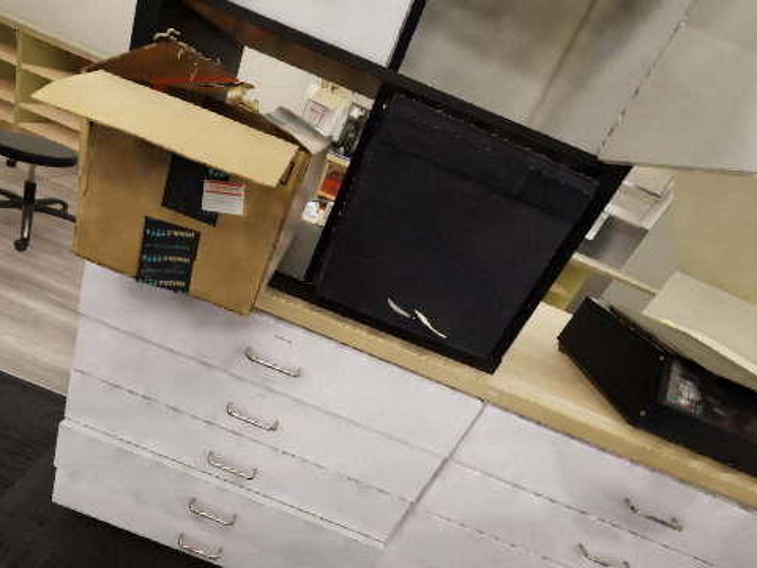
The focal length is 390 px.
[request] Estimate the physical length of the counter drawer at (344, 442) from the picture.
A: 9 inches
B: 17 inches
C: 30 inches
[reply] C: 30 inches
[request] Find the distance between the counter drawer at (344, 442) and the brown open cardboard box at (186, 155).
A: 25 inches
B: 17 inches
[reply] A: 25 inches
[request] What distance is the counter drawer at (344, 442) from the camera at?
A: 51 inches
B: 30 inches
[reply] B: 30 inches
